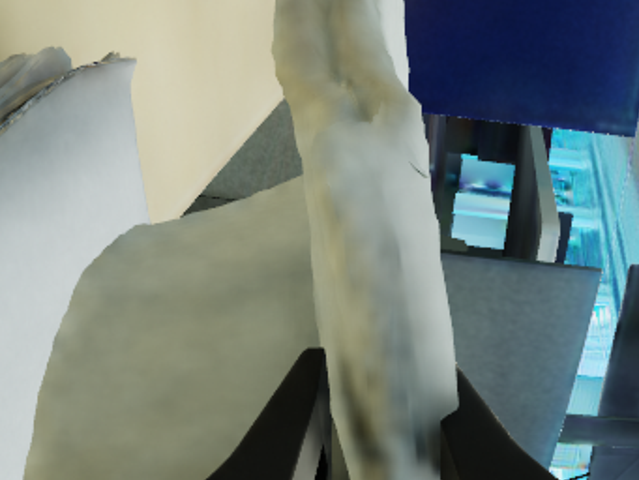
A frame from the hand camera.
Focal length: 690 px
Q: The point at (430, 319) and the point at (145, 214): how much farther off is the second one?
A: Compared with the point at (430, 319), the point at (145, 214) is farther from the lens by 22.1 cm.
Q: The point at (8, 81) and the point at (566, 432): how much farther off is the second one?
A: Compared with the point at (8, 81), the point at (566, 432) is farther from the lens by 101.0 cm.
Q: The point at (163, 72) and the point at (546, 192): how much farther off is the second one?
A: Compared with the point at (163, 72), the point at (546, 192) is farther from the lens by 66.5 cm.
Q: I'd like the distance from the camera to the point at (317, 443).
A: The depth of the point at (317, 443) is 8.7 cm.
